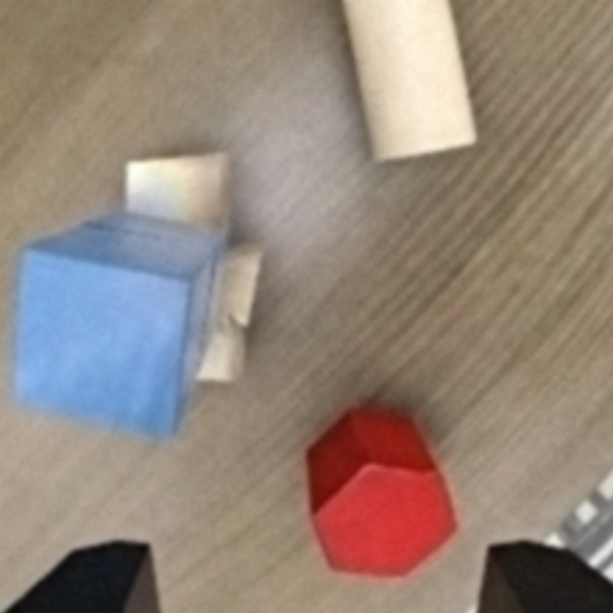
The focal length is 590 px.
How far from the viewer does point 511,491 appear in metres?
0.212

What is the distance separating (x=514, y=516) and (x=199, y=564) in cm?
12.1

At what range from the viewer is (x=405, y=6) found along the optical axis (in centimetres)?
14.0

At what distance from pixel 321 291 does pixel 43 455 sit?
4.70 inches

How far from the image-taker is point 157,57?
0.169 metres

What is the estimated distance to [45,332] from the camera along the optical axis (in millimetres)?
94

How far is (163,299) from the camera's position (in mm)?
94

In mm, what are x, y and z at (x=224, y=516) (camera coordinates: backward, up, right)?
(-209, -78, -30)

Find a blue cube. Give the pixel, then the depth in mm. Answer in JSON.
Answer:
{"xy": [118, 332], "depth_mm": 95}

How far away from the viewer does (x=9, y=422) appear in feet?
0.650

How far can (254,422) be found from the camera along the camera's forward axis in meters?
0.200

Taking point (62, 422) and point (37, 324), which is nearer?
point (37, 324)

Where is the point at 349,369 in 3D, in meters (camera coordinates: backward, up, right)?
(-0.197, -0.021, 0.014)

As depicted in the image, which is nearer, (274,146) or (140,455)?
(274,146)

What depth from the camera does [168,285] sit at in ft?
0.305

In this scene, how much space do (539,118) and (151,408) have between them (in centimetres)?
15.3

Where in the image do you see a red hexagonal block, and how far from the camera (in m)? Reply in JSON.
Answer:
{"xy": [388, 525], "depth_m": 0.165}

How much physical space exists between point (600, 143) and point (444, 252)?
6.8 cm
